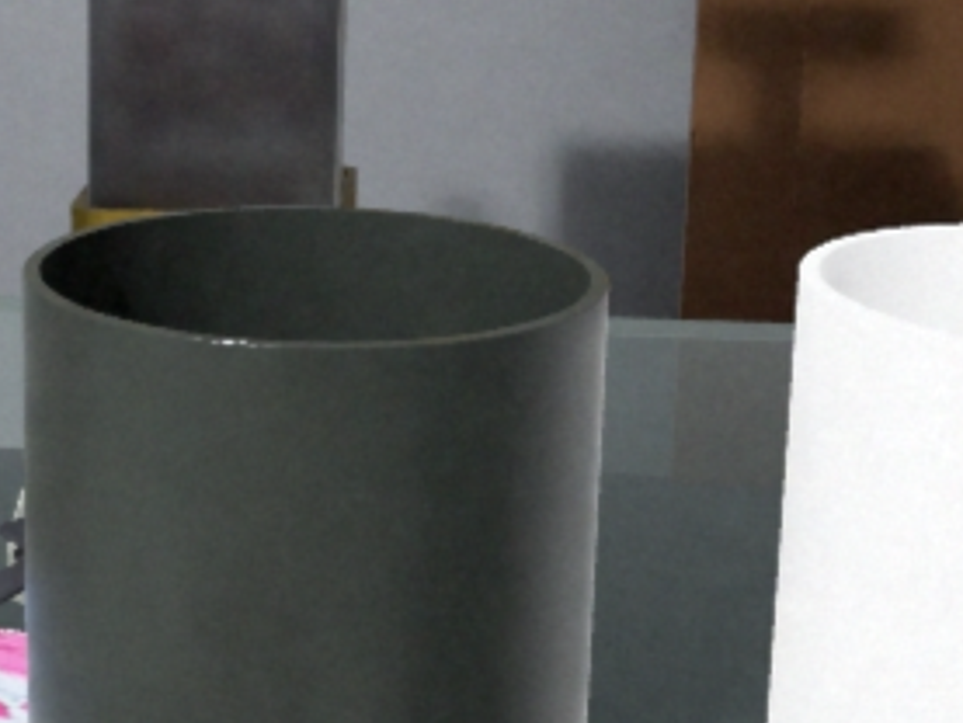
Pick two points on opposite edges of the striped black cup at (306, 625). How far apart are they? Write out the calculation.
True size ≈ 9.7 cm
Edges: (25, 625), (591, 625)
Size in pixels = 591 - 25 = 566 px
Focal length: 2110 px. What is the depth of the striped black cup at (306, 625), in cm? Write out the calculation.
Depth = focal length × true size / size in pixels = 2110 × 9.7 / 566 = 36.2 cm
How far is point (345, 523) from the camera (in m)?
0.329
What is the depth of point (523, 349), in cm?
33.4
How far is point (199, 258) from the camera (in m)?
0.419
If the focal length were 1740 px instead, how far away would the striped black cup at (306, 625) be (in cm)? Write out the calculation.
Depth = focal length × true size / size in pixels = 1740 × 9.7 / 566 = 29.8 cm
